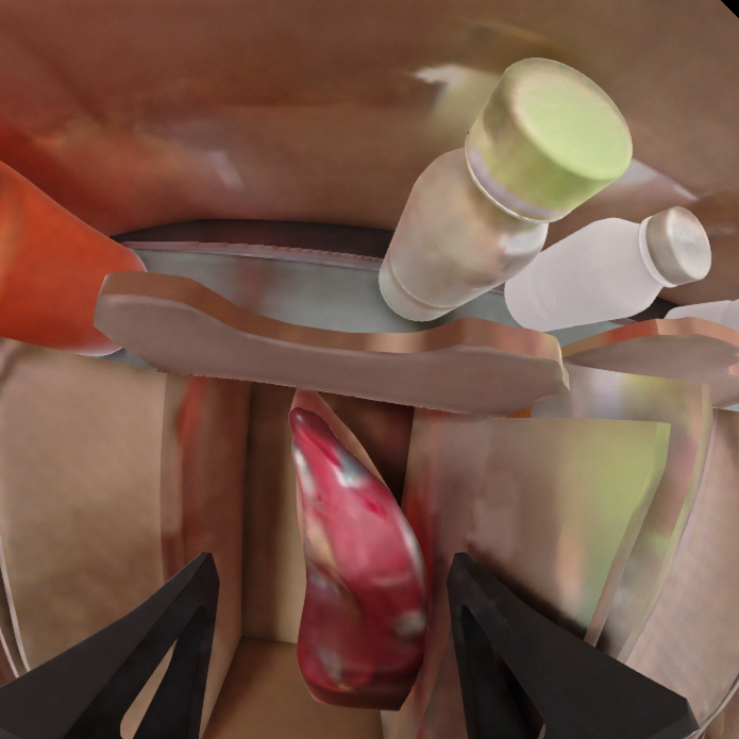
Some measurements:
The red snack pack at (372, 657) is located 8 cm from the end effector's fingertips.
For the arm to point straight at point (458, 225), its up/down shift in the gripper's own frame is 9 cm up.
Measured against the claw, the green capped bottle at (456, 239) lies right.
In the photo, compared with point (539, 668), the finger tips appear higher.
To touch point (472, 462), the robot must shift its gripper 5 cm right, 1 cm up and 4 cm forward.
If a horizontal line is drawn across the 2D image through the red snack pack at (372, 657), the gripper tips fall above it.
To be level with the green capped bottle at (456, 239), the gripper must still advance 5 cm.
